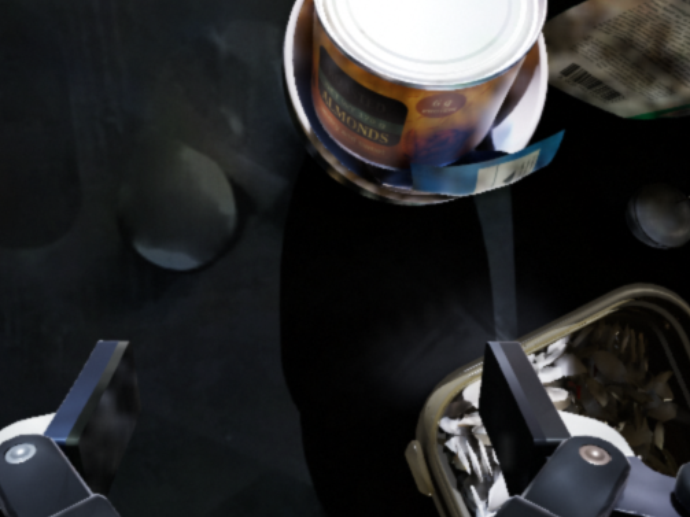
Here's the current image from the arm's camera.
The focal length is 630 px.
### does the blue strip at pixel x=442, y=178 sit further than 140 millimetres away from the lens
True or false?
True.

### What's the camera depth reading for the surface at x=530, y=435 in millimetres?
121 millimetres.

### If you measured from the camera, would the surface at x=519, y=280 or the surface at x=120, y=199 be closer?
The surface at x=120, y=199.

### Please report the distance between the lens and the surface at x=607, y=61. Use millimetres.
309 millimetres.

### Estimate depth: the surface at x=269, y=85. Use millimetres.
316 millimetres.

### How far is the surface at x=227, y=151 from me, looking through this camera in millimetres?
311 millimetres.

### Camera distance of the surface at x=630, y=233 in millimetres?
359 millimetres.

